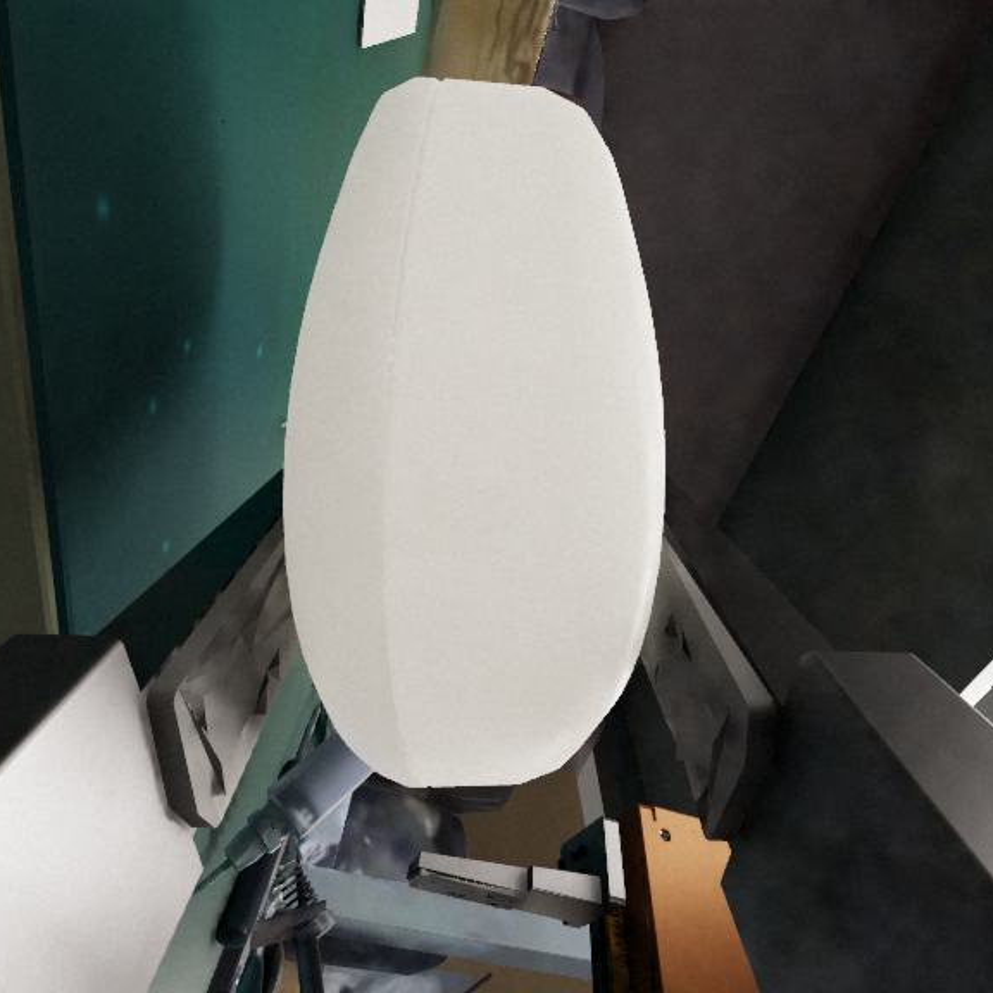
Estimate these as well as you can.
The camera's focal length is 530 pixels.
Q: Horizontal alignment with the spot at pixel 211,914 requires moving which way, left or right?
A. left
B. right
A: A. left
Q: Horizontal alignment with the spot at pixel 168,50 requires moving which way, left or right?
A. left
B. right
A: A. left
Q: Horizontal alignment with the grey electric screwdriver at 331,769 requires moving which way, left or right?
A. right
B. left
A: B. left
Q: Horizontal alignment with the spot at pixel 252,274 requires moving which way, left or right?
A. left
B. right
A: A. left
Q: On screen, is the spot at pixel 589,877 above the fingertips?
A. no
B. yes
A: A. no
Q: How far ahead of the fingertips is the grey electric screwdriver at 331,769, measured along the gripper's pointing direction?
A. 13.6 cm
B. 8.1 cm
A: A. 13.6 cm
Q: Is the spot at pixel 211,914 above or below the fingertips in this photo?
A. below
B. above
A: A. below
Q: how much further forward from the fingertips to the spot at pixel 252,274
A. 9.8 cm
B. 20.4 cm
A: A. 9.8 cm
